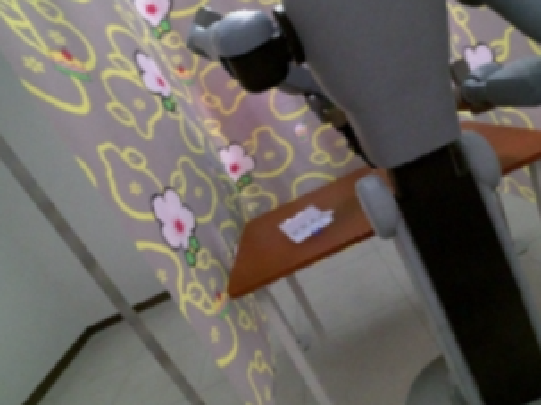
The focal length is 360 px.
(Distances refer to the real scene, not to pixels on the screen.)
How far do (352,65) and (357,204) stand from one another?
1.981ft

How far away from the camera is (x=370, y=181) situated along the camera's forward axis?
2.285 feet

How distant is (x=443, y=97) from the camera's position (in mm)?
580

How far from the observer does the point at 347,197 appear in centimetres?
121.4

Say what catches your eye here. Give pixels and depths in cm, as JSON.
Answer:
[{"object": "clear plastic compartment box", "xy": [309, 222], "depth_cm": 109.5}]

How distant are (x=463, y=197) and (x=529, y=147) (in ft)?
1.400

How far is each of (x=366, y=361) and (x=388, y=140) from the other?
1202mm

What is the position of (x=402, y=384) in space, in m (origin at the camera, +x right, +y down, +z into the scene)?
(0.530, 0.701, 1.280)

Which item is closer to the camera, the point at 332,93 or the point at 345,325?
the point at 332,93

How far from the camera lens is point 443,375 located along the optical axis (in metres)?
0.926

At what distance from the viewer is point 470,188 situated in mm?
636

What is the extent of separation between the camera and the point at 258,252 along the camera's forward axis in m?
1.152

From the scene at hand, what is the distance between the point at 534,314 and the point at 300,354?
657mm

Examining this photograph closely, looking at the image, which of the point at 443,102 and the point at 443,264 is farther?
the point at 443,264

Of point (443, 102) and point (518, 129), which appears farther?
point (518, 129)

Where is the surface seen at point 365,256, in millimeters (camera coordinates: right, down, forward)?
(674, 361, 2280)

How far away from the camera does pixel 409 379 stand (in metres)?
1.283

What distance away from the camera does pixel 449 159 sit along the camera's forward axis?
2.075ft
